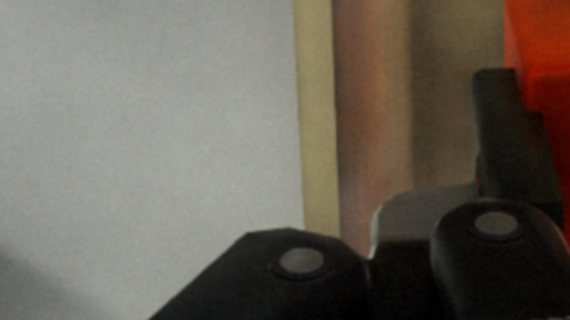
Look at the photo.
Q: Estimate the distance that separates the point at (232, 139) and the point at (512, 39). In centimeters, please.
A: My estimate is 7.8 centimeters.
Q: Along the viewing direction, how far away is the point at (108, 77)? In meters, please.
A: About 0.235 meters.
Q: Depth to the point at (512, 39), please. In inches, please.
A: I'd say 6.5 inches.
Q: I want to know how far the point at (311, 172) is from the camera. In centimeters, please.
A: Approximately 16.2 centimeters.
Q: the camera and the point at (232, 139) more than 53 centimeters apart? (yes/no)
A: no
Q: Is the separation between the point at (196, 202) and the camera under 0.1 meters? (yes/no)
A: no
